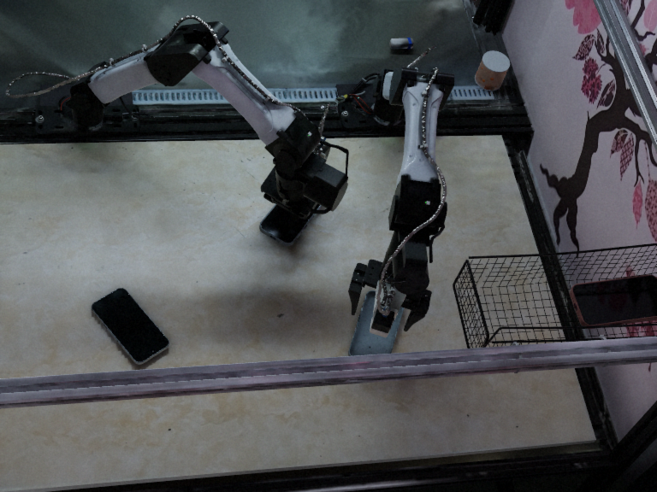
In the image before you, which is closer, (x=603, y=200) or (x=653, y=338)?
(x=653, y=338)

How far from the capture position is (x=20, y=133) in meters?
2.066

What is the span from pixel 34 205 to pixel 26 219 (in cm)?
3.6

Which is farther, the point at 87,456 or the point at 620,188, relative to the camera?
the point at 620,188

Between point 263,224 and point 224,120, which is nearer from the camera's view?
point 263,224

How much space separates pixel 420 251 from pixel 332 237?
37.6 cm

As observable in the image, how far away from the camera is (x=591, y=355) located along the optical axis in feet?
4.881

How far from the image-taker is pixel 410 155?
5.708 feet

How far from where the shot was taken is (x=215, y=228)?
6.621 ft

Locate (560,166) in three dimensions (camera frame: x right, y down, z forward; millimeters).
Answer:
(471, -160, 2169)

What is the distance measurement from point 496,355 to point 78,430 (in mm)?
717

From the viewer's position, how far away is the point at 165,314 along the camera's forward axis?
6.229ft

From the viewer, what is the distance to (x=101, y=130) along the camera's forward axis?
6.846 feet

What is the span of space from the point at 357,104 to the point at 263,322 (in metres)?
0.562

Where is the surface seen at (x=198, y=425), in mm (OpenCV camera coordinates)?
(-217, 302, 1792)

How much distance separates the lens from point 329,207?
1.858 metres

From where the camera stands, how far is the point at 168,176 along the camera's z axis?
2.068 metres
